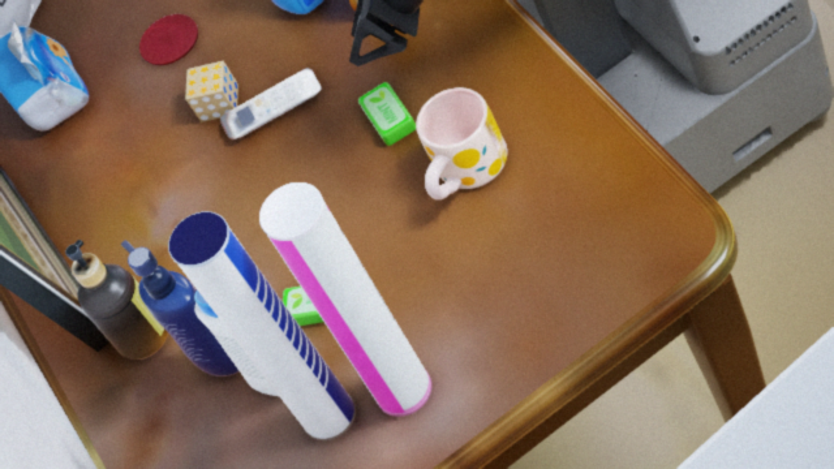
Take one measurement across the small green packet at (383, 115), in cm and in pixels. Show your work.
Real size ≈ 4.7 cm
Edges: (372, 123), (402, 103)
Size in pixels = √((402 − 372)² + (123 − 103)²) = 36 px
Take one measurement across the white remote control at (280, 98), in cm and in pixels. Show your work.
Real size ≈ 14.3 cm
Edges: (224, 130), (316, 78)
Size in pixels = √((316 − 224)² + (130 − 78)²) = 106 px
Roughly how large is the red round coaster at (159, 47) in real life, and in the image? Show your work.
Real size ≈ 9.0 cm
Edges: (140, 54), (196, 26)
Size in pixels = √((196 − 140)² + (54 − 26)²) = 63 px
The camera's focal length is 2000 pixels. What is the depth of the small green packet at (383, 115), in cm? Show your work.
Distance from the camera = focal length × real size / size in pixels = 2000 × 4.7 / 36 = 261.1 cm
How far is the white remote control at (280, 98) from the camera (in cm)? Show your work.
Distance from the camera = focal length × real size / size in pixels = 2000 × 14.3 / 106 = 269.8 cm
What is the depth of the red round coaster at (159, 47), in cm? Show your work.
Distance from the camera = focal length × real size / size in pixels = 2000 × 9.0 / 63 = 285.7 cm
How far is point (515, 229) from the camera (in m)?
2.485
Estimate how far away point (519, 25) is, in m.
2.668
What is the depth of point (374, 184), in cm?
259.6
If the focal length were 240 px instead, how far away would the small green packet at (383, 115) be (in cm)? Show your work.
Distance from the camera = focal length × real size / size in pixels = 240 × 4.7 / 36 = 31.3 cm
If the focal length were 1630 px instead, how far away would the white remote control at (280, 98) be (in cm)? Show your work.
Distance from the camera = focal length × real size / size in pixels = 1630 × 14.3 / 106 = 219.9 cm
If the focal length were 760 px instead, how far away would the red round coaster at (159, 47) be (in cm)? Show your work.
Distance from the camera = focal length × real size / size in pixels = 760 × 9.0 / 63 = 108.6 cm
